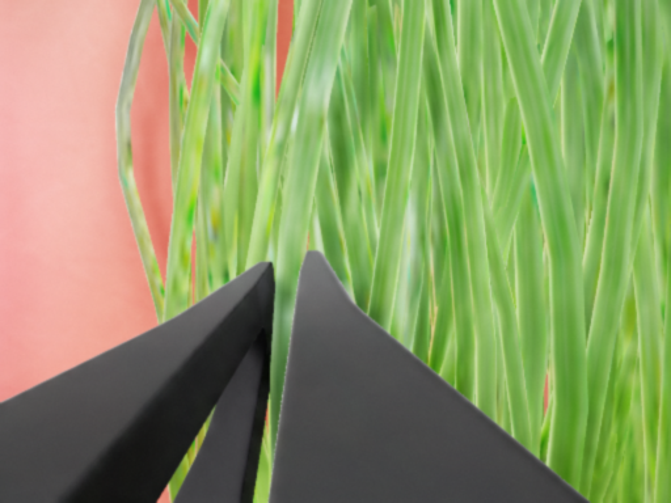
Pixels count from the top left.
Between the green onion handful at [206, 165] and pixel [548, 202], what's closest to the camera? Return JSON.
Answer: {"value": "pixel [548, 202]"}
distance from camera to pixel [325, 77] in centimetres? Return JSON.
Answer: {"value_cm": 7.9}
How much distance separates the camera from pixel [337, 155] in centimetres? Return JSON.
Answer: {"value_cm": 8.8}
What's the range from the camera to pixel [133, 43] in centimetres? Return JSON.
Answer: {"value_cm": 10.8}
